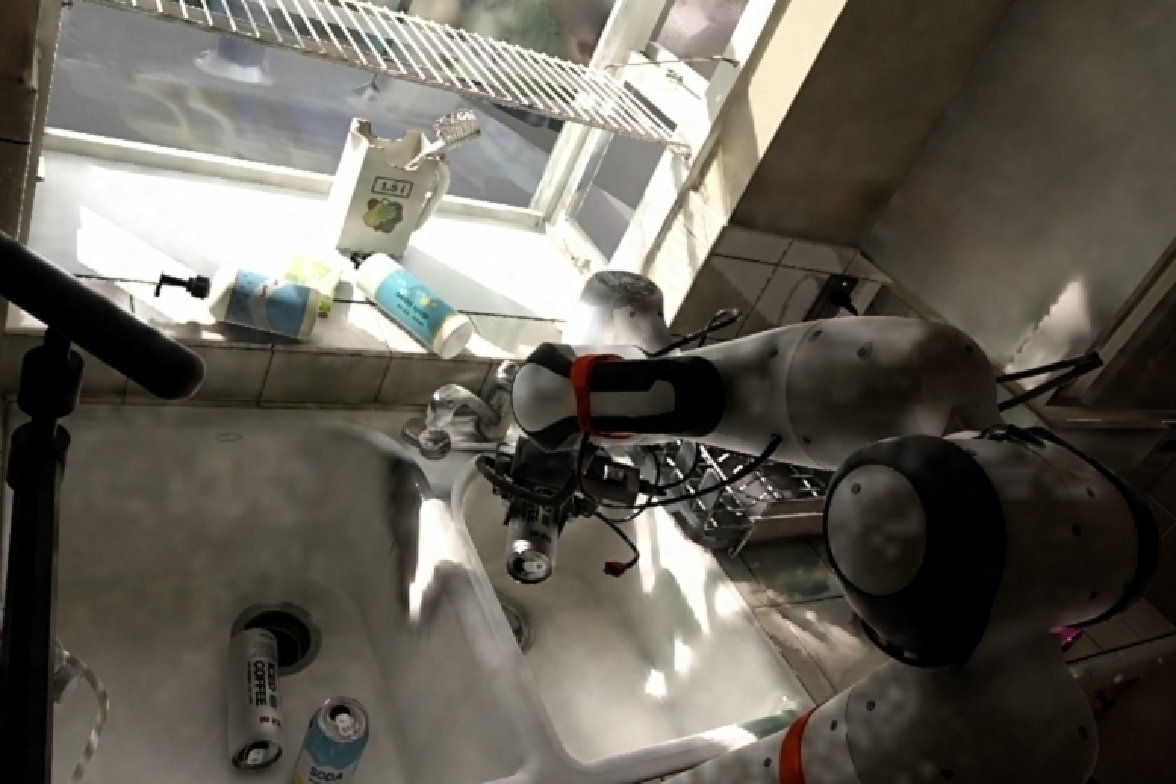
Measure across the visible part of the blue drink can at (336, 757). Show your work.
Actual span ≈ 6.3 cm
Edge pixels: (302, 744), (356, 766)
Span in pixels = √((356 − 302)² + (766 − 744)²) = 58 px
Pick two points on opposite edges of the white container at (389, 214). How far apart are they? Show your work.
Actual span ≈ 19.8 cm
Edge pixels: (370, 253), (407, 130)
Span in pixels = √((407 − 370)² + (253 − 130)²) = 128 px
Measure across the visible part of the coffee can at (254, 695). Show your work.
Actual span ≈ 15.9 cm
Edge pixels: (253, 628), (256, 770)
Span in pixels = √((256 − 253)² + (770 − 628)²) = 142 px
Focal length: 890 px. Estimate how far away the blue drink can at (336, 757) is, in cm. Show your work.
Distance = focal length × actual span ÷ span in pixels = 890 × 6.3 ÷ 58 = 96.7 cm
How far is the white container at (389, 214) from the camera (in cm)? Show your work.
Distance = focal length × actual span ÷ span in pixels = 890 × 19.8 ÷ 128 = 137.7 cm
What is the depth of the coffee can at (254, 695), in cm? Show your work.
Distance = focal length × actual span ÷ span in pixels = 890 × 15.9 ÷ 142 = 99.7 cm
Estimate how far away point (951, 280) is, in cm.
135.4
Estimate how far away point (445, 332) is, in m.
1.19
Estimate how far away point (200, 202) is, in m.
1.31
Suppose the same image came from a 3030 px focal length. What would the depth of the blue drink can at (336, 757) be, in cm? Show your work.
Distance = focal length × actual span ÷ span in pixels = 3030 × 6.3 ÷ 58 = 329.1 cm
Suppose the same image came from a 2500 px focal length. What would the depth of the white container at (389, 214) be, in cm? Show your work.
Distance = focal length × actual span ÷ span in pixels = 2500 × 19.8 ÷ 128 = 386.7 cm
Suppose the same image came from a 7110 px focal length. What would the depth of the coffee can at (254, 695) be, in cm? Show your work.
Distance = focal length × actual span ÷ span in pixels = 7110 × 15.9 ÷ 142 = 796.1 cm
